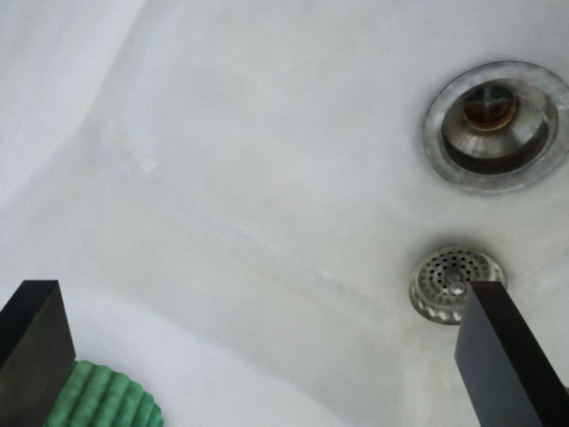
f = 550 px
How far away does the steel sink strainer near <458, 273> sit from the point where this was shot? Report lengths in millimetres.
~484mm

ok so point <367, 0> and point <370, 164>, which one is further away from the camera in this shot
point <370, 164>

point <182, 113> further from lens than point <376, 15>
yes

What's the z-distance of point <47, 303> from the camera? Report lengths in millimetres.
~108mm

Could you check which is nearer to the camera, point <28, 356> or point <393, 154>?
point <28, 356>

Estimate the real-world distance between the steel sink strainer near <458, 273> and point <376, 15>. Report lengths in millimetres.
~235mm

